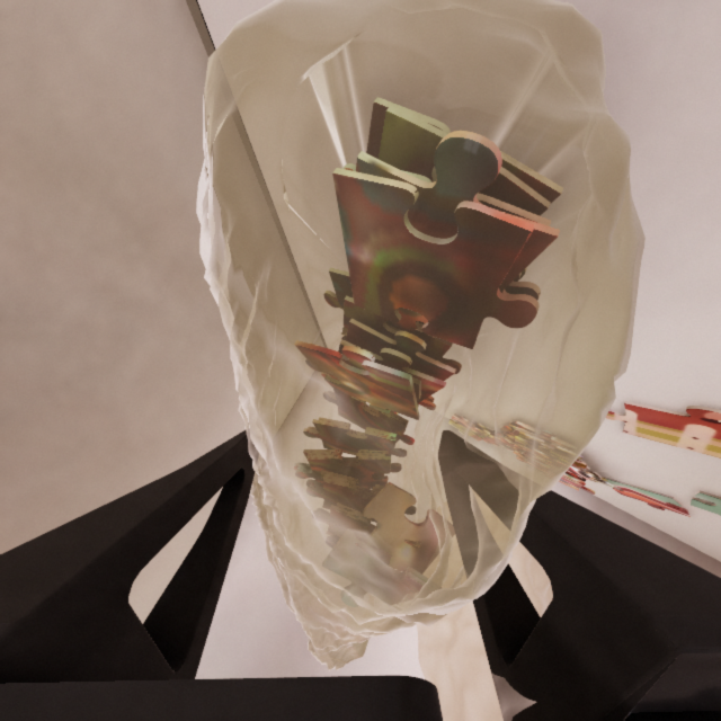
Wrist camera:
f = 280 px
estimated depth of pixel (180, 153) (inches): 4.3
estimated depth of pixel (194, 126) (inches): 4.3
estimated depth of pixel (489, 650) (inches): 3.0
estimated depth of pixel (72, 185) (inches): 3.3
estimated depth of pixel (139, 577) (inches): 9.1
